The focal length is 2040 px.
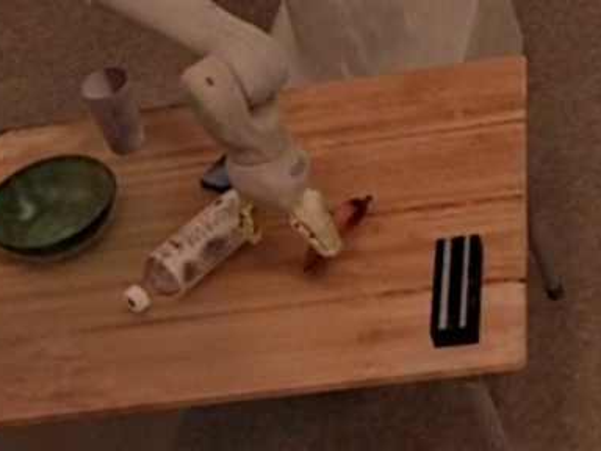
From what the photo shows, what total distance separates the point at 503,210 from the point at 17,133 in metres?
0.794

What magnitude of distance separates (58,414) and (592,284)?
3.169 ft

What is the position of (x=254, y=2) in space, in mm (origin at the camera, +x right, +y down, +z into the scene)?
(-89, -432, 3943)

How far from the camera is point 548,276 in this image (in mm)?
3097

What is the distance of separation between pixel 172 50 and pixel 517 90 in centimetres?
122.4

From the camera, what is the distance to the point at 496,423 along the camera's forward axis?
8.230ft

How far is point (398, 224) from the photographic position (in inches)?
104.44

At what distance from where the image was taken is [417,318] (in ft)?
8.245

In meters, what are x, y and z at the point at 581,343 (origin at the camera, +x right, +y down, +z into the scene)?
(0.420, 0.177, 3.047)

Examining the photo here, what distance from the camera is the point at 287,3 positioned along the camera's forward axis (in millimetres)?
3133

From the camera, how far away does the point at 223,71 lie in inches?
91.43

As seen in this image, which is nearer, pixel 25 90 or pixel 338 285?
pixel 338 285

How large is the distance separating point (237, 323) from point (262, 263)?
0.357 feet

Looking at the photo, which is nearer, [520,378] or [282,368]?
[282,368]

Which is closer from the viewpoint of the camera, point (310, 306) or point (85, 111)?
point (310, 306)

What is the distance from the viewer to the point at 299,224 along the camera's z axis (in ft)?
8.045

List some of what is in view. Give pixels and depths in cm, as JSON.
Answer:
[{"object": "cup", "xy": [105, 96], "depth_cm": 290.5}, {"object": "dark green bowl", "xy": [41, 216], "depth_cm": 283.6}, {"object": "bottle", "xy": [165, 277], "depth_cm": 261.5}, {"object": "black box", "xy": [451, 256], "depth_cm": 253.8}]

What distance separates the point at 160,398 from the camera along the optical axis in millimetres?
2521
